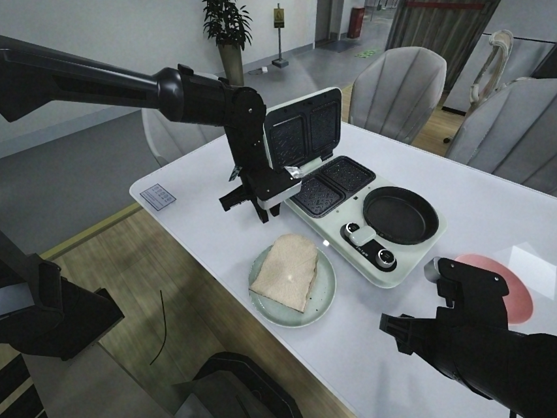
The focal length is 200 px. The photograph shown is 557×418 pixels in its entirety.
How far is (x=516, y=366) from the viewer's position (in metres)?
0.121

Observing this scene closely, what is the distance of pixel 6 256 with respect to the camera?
260mm

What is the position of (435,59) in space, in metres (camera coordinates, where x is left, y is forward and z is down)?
(-0.803, 0.964, -0.760)

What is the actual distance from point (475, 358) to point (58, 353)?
576 mm

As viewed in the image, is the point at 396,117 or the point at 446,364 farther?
the point at 396,117

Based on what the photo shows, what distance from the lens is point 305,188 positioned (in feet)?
1.782

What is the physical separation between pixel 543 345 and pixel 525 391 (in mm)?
31

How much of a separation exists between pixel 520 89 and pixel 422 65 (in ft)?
1.447

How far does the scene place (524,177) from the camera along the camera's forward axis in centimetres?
82.6

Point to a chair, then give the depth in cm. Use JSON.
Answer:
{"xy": [385, 108], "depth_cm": 120.5}

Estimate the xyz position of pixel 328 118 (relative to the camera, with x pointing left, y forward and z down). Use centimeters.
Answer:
(-14.3, 54.6, -24.8)

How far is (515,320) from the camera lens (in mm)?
321

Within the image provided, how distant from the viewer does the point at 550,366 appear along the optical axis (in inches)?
4.07

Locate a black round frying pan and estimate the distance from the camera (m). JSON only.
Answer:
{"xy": [396, 209], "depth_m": 0.482}

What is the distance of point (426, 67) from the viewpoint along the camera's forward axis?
100.0cm

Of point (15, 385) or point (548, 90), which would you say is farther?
point (548, 90)

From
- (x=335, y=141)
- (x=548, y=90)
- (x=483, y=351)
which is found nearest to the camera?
(x=483, y=351)

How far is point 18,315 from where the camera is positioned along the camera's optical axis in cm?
27.5

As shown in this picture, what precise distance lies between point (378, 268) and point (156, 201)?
610mm

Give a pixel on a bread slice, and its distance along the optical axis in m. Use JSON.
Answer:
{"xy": [279, 281], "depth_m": 0.385}
